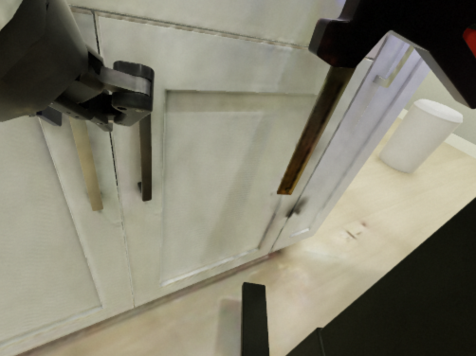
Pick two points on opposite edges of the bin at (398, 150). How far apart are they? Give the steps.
Real span: about 29.3 cm
Opposite edges: (402, 120), (435, 150)
Apparent span = sqrt((435 - 402)^2 + (150 - 120)^2) = 45 px
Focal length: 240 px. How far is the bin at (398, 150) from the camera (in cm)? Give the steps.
Depth = focal length * real span / apparent span = 240 * 29.3 / 45 = 156.3 cm
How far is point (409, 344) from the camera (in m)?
0.18
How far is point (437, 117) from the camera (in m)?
1.47
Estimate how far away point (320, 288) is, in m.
0.86
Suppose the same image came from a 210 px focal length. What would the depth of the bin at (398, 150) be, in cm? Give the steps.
Depth = focal length * real span / apparent span = 210 * 29.3 / 45 = 136.7 cm
